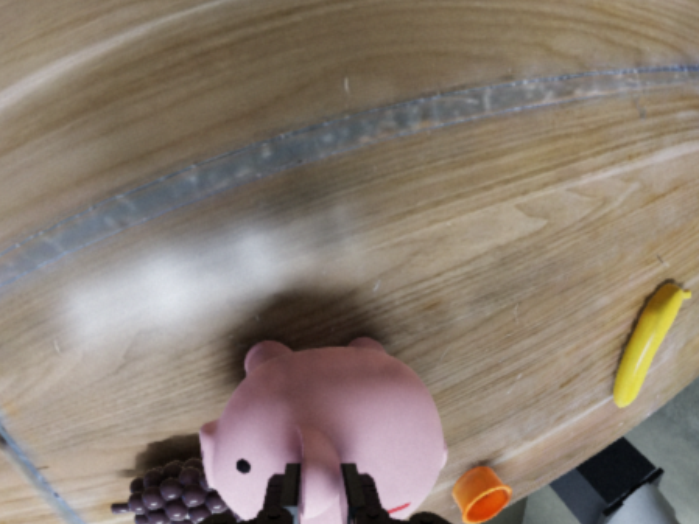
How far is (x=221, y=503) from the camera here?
0.24 metres

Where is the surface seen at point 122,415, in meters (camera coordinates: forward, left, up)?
(0.260, 0.165, -0.111)

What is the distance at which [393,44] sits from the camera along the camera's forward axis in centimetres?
23.8

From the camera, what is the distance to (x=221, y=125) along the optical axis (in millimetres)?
225

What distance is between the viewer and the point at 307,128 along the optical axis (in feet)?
0.79

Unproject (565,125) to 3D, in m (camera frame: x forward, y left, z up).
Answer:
(0.292, -0.171, 0.110)

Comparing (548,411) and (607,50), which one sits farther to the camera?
(548,411)

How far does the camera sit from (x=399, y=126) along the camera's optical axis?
256 millimetres

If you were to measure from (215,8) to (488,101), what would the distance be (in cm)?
18.4

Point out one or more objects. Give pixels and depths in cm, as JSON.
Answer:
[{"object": "yellow banana", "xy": [623, 389], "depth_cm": 39.8}, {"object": "orange cup", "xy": [477, 507], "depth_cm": 38.9}]

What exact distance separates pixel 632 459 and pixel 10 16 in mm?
1057

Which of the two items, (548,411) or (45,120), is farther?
(548,411)

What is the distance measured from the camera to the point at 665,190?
352 millimetres

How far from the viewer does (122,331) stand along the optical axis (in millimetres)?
243

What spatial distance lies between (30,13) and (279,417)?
0.27 m

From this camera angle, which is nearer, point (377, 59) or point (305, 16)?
point (305, 16)

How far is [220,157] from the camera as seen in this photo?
230 mm

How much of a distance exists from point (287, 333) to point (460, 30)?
0.776 feet
